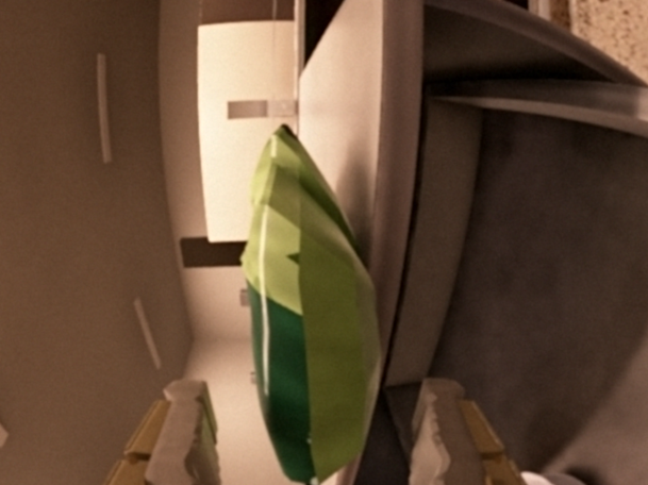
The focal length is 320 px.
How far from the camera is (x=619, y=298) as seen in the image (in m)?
0.182

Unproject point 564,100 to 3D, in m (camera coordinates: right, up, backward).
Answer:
(0.162, 0.098, -0.157)

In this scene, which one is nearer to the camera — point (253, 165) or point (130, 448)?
point (130, 448)

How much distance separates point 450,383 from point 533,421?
0.297 meters

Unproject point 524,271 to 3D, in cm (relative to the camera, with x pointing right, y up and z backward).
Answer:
(23.1, -3.1, -31.6)

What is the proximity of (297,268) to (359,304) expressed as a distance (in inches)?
1.08

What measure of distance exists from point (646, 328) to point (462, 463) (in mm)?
237

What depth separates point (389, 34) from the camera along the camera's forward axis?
0.380ft

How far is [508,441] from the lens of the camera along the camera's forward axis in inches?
11.81

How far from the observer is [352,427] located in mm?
99

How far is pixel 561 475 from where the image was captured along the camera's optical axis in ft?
0.571

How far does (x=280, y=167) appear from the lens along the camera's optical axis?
6.14 inches

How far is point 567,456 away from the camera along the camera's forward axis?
20.0 centimetres

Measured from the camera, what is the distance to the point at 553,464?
0.215 metres

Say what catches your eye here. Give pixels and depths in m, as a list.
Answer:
- green chip bag (333, 345): 0.104 m

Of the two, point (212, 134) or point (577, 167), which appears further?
point (212, 134)

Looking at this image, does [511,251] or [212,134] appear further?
[212,134]

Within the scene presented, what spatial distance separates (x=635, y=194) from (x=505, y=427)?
310mm
